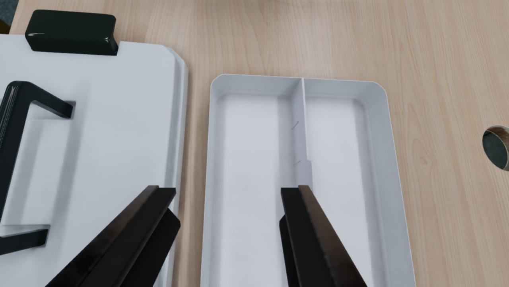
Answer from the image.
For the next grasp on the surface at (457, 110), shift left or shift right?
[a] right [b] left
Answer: [a] right
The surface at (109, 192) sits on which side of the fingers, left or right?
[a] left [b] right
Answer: [a] left
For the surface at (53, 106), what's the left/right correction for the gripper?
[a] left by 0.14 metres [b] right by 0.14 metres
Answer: [a] left by 0.14 metres
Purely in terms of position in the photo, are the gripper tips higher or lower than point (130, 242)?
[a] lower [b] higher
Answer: [b] higher
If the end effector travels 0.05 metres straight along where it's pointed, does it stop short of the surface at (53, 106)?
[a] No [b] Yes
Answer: [b] Yes
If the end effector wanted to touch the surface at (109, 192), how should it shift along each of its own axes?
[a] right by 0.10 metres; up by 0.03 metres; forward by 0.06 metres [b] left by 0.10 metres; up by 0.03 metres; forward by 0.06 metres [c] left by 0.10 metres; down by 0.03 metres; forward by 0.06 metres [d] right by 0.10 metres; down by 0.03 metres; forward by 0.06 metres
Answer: [c] left by 0.10 metres; down by 0.03 metres; forward by 0.06 metres
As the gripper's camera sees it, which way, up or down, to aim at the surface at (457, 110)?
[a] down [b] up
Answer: [b] up
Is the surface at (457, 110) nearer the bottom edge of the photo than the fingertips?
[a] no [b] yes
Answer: [a] no
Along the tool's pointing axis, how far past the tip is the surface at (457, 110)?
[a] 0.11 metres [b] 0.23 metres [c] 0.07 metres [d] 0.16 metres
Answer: [d] 0.16 metres
